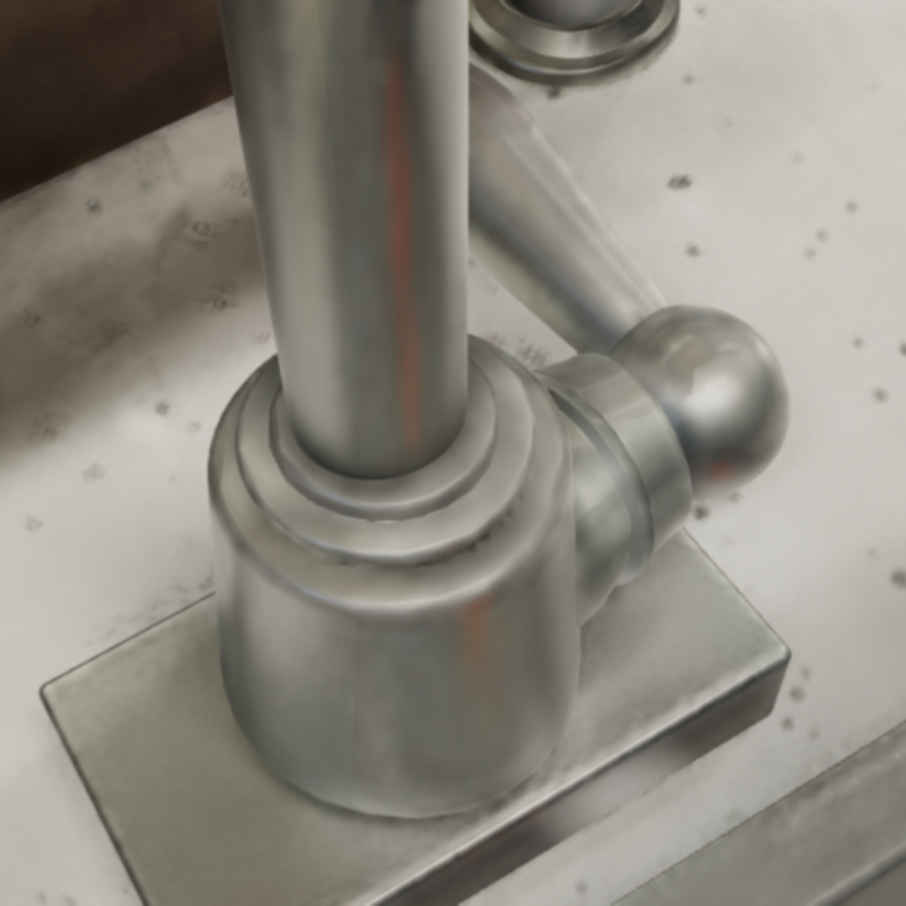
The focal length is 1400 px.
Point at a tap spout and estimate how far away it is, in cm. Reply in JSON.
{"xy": [351, 106], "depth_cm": 9.9}
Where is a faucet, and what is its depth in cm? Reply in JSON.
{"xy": [412, 670], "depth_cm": 14.6}
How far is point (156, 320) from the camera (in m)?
0.254
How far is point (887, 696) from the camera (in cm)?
19.9
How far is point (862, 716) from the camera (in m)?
0.197
